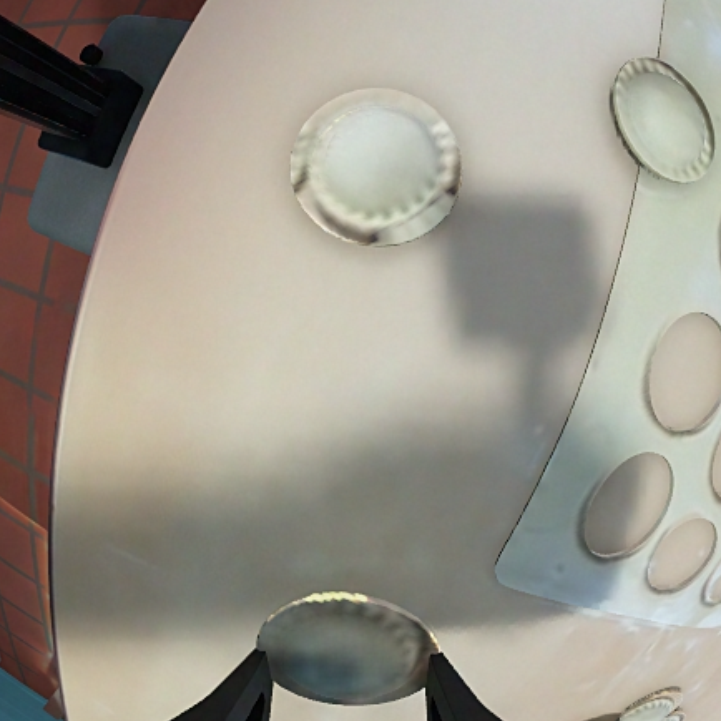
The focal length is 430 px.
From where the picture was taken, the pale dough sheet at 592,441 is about 0.129 m away.
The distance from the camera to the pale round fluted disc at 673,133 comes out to 0.099 m.
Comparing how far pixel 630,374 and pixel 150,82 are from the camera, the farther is pixel 150,82.
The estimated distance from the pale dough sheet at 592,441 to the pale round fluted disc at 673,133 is 0.107 m.
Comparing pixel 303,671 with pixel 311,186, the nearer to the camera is pixel 303,671.
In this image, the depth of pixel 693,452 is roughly 0.129 m.
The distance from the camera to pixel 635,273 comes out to 0.119 m.
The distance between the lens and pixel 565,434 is 0.130 m.
